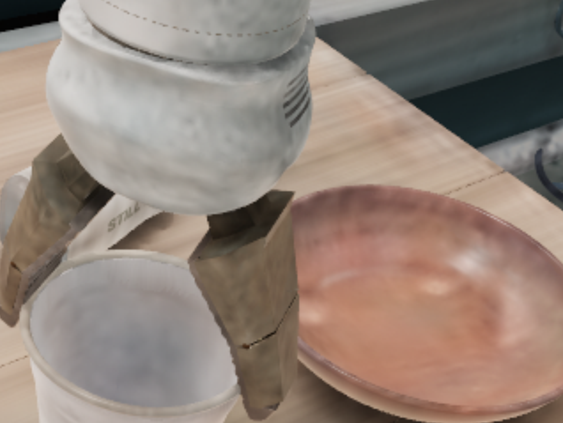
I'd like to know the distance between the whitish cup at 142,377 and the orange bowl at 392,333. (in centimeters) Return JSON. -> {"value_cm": 22.5}
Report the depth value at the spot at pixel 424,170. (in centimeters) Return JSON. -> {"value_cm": 97.4}
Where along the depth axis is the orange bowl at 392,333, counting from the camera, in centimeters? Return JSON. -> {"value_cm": 79.7}
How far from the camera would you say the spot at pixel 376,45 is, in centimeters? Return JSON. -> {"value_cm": 124.7}
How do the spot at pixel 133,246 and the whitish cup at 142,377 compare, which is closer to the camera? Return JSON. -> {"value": "whitish cup at 142,377"}
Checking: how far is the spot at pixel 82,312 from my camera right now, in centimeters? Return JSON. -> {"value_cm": 58.9}
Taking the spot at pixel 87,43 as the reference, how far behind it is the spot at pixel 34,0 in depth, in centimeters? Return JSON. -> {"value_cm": 67.8}
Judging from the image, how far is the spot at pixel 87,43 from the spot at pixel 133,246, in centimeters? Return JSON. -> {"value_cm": 40.4}
